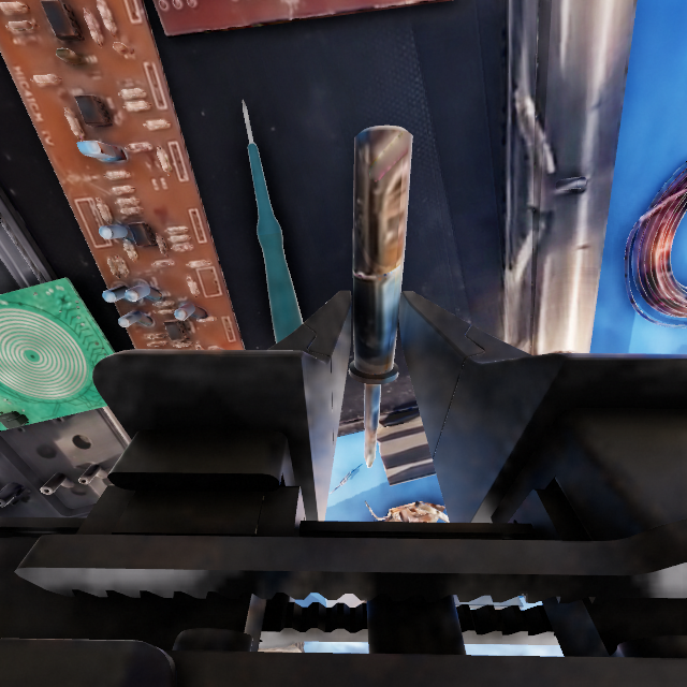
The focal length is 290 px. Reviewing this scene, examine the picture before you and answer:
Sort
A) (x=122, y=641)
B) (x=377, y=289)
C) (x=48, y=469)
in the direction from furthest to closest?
(x=48, y=469), (x=377, y=289), (x=122, y=641)

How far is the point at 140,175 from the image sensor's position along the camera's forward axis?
123 mm

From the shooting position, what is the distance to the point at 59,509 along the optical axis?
19.1 centimetres

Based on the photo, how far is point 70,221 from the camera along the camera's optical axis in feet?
0.421

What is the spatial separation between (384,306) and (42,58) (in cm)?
15.2

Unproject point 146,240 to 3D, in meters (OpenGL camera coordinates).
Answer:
(-0.087, 0.045, -0.130)

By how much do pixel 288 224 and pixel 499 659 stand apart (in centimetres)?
14.6

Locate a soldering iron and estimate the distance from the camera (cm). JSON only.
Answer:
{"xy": [376, 362], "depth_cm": 10.8}

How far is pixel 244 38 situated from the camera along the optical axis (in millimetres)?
110

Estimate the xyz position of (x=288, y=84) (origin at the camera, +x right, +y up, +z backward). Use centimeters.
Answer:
(-2.2, 10.3, -11.7)

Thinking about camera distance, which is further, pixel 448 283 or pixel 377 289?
pixel 448 283

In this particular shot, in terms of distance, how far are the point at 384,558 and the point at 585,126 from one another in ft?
0.611

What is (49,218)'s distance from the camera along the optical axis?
0.127m

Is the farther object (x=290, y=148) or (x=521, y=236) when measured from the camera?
(x=521, y=236)

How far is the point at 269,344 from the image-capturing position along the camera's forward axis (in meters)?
0.161

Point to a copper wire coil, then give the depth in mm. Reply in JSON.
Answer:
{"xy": [646, 264], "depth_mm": 165}

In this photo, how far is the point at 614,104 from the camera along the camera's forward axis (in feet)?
0.396

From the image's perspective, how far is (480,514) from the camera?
0.062 m

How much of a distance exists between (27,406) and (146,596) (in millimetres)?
184
